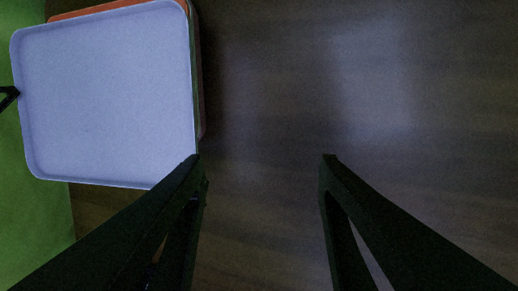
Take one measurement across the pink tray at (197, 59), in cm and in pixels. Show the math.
Actual span: about 18.5 cm
Edges: (193, 6), (202, 137)
Apparent span = sqrt((202 - 193)^2 + (137 - 6)^2) = 131 px
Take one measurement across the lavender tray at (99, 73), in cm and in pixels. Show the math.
Actual span: about 22.6 cm
Edges: (96, 13), (122, 187)
Apparent span = sqrt((122 - 96)^2 + (187 - 13)^2) = 176 px
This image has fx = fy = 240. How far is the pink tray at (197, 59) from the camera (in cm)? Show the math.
Distance from the camera = focal length * actual span / apparent span = 240 * 18.5 / 131 = 33.9 cm
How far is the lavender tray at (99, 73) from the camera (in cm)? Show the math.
Distance from the camera = focal length * actual span / apparent span = 240 * 22.6 / 176 = 30.8 cm
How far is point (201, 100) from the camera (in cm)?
36.1
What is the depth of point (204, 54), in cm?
37.4
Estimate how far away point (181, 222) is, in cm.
8.3
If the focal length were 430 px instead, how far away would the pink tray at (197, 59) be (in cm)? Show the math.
Distance from the camera = focal length * actual span / apparent span = 430 * 18.5 / 131 = 60.7 cm
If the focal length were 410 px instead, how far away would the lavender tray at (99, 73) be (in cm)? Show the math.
Distance from the camera = focal length * actual span / apparent span = 410 * 22.6 / 176 = 52.6 cm
